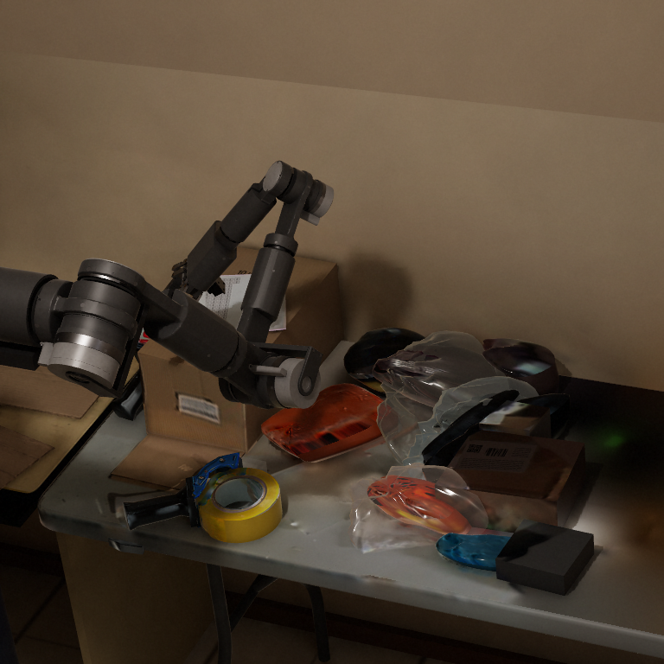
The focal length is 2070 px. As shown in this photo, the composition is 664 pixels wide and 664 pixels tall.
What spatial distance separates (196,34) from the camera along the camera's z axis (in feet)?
11.70

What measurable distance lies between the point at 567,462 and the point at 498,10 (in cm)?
72.8

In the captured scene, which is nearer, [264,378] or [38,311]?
[38,311]

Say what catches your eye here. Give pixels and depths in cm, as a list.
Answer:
- tape gun (221,490): 337.2 cm
- labelled cardboard box (535,473): 327.3 cm
- dark grey box (530,561): 314.9 cm

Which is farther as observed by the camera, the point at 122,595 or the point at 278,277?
the point at 122,595

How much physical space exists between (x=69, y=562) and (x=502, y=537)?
2.878 feet

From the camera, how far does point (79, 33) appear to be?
366.8cm

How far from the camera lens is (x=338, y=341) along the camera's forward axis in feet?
12.37

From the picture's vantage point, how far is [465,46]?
3364mm

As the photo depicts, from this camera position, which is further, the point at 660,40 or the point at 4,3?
the point at 4,3

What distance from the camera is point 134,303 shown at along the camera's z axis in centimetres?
282.4

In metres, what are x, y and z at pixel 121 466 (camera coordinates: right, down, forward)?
(-0.357, 0.228, 3.514)

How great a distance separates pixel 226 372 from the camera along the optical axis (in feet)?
9.92

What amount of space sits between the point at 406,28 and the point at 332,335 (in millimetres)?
626

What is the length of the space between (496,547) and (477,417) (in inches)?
11.37

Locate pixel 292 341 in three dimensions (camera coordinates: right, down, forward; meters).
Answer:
(-0.068, 0.017, 3.596)

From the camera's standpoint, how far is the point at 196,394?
350.1 centimetres

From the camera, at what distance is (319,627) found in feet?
13.48
